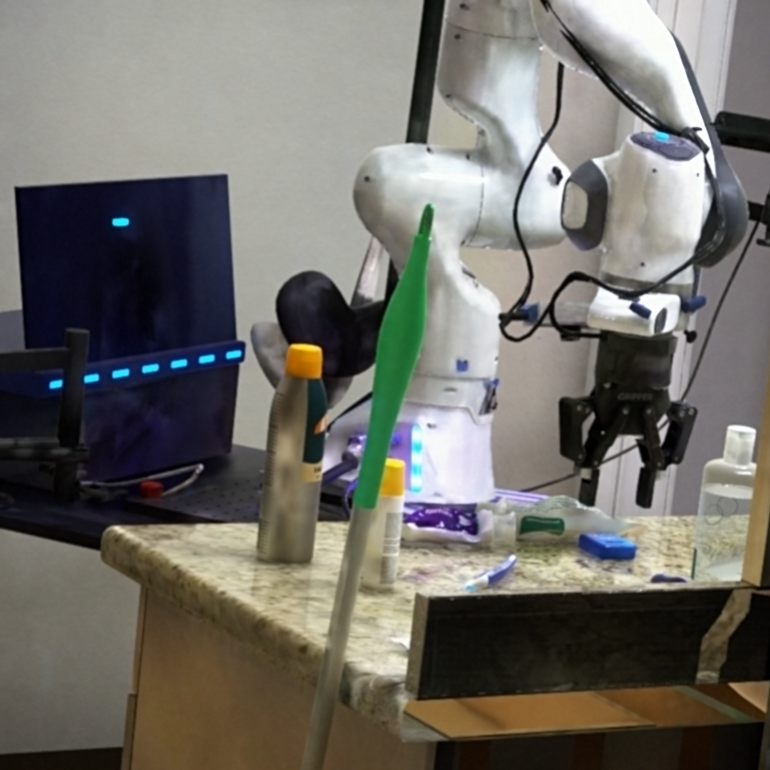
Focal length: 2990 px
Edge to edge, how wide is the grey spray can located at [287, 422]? 0.05 metres
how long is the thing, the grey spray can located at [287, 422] 0.17 metres
